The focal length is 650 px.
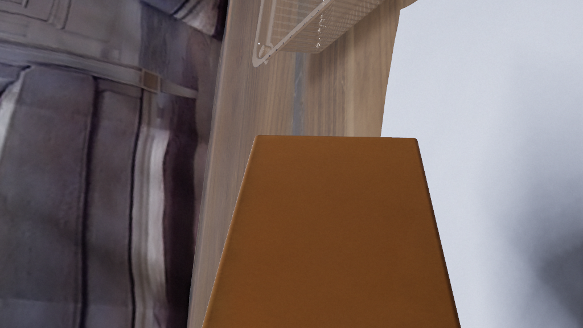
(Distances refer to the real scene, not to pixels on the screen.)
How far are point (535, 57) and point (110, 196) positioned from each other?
55.6 cm

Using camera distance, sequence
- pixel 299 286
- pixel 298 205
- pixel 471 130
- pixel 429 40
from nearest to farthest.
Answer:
pixel 299 286
pixel 298 205
pixel 471 130
pixel 429 40

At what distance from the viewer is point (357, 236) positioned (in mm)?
117

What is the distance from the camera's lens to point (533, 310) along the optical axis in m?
0.218

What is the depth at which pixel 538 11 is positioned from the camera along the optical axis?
24.9cm

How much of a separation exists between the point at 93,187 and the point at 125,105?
0.326 ft

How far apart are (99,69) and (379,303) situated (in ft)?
2.283

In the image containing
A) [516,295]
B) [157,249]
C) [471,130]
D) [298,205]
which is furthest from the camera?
[157,249]

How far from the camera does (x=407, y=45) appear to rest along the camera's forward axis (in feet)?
1.151

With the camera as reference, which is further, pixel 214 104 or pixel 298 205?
pixel 214 104

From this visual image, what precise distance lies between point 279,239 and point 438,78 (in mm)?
213

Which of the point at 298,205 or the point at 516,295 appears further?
the point at 516,295

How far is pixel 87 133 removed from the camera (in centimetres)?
72.6

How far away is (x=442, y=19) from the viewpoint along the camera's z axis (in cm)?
32.2

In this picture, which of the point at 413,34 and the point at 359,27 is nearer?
the point at 413,34

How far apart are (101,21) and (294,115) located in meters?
0.380

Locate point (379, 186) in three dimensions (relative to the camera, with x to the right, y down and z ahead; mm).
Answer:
(18, 5, 133)

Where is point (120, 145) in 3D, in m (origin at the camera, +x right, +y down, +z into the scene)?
(-0.193, -0.021, 0.739)

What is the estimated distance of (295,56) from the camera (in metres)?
0.540

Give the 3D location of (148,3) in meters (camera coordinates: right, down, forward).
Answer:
(-0.178, -0.200, 0.814)

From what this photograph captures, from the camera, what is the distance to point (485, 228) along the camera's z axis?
0.819ft

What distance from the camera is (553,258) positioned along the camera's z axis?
0.705ft

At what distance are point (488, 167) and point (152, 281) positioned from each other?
488 millimetres
